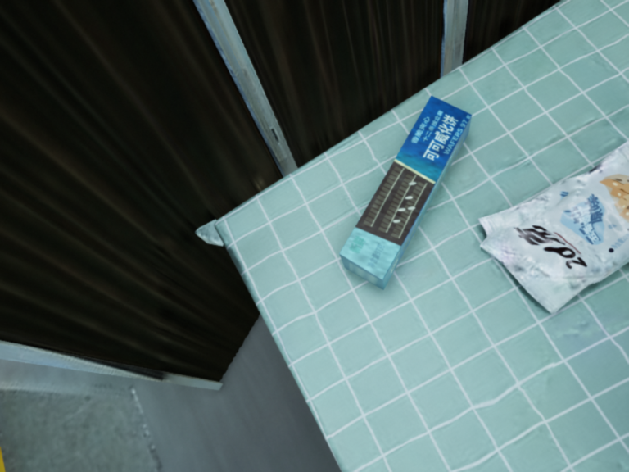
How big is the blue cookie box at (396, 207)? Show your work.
Physical span ≈ 20.7 cm
Opposite edges: (359, 276), (452, 105)
Span in pixels = sqrt((452 - 359)^2 + (276 - 105)^2) = 195 px
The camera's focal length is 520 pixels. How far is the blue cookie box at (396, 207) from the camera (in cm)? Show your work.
Distance from the camera = focal length * physical span / span in pixels = 520 * 20.7 / 195 = 55.2 cm
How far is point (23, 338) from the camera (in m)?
0.641
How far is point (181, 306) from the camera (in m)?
0.955
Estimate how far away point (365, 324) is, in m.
0.519
